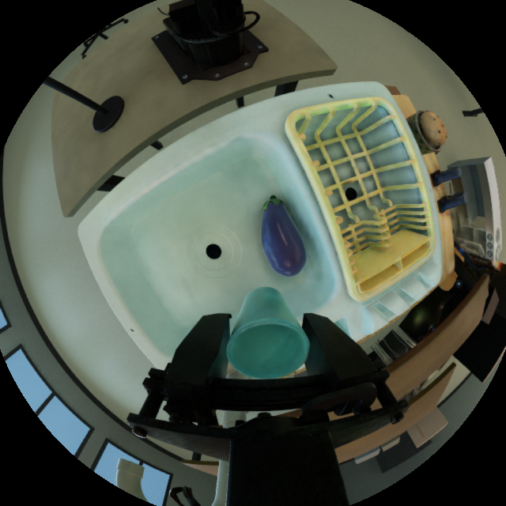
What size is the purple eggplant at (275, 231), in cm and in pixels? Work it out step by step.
Physical span ≈ 7.3 cm
Edges: (263, 206), (297, 274)
Span in pixels = √((297 − 263)² + (274 − 206)²) = 76 px
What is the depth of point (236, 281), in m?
0.216
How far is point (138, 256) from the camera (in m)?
0.208
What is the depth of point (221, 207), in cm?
19.8
